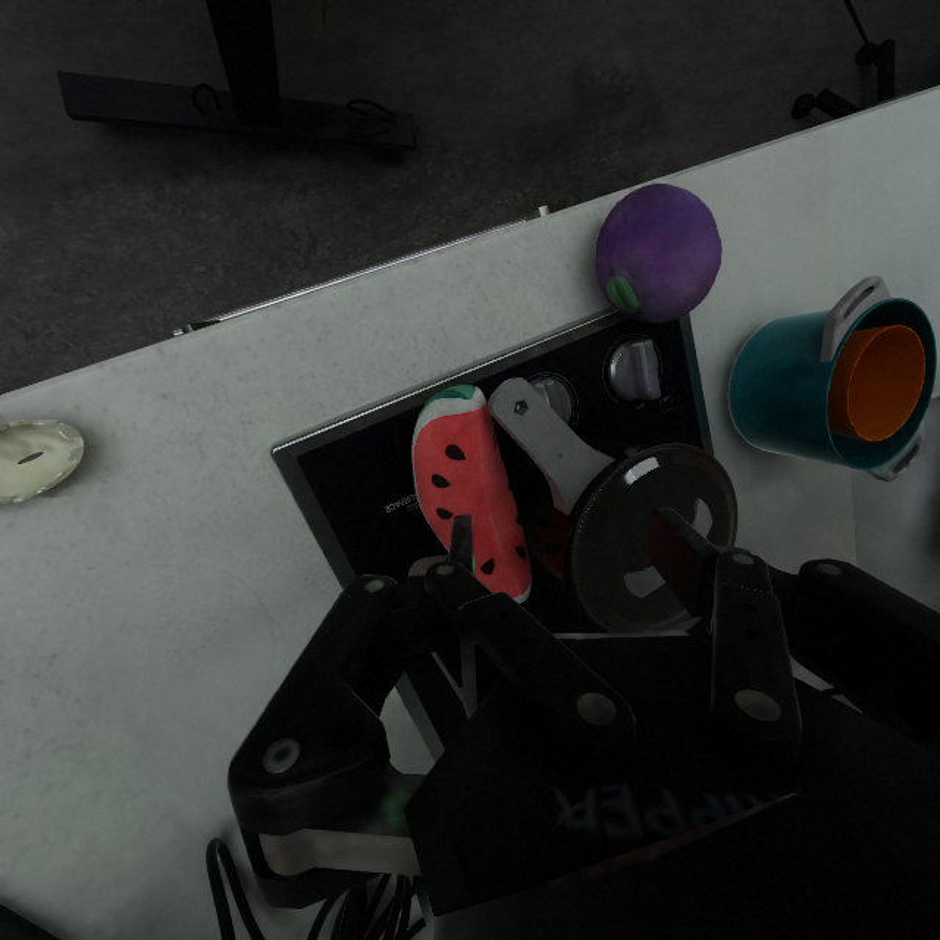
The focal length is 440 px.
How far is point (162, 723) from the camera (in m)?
0.26
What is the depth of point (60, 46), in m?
0.80
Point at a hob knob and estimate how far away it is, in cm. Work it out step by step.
Position in the image: (627, 373)
Opposite edges: (630, 339), (635, 399)
Size in the image = sqrt((635 - 630)^2 + (399 - 339)^2) = 60 px
Actual size: about 4.1 cm
Distance = focal length * actual size / size in the image = 440 * 4.1 / 60 = 30.1 cm
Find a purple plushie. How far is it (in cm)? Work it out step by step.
Position in the image: (646, 241)
Opposite edges: (602, 225), (714, 281)
Size in the image = sqrt((714 - 602)^2 + (281 - 225)^2) = 125 px
Actual size: about 7.4 cm
Distance = focal length * actual size / size in the image = 440 * 7.4 / 125 = 26.0 cm
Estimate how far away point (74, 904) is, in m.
0.26
